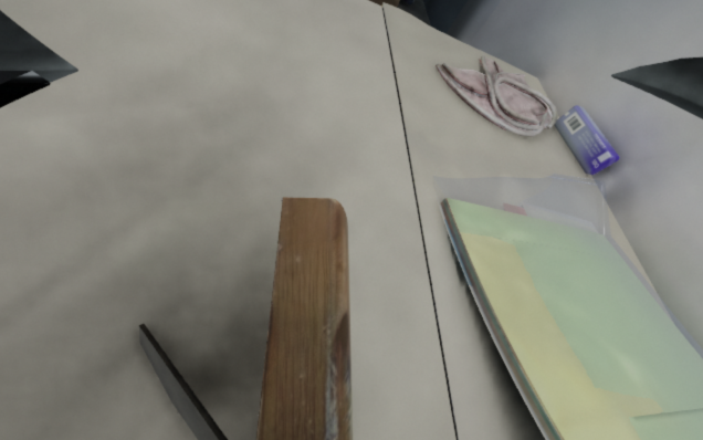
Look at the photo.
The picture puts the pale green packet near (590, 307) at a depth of 293 millimeters.
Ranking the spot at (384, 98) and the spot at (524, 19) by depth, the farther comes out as the spot at (524, 19).
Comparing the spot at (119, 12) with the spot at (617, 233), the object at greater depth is the spot at (617, 233).
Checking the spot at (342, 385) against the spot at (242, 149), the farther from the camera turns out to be the spot at (242, 149).
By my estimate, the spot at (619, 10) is 595 millimeters from the camera.
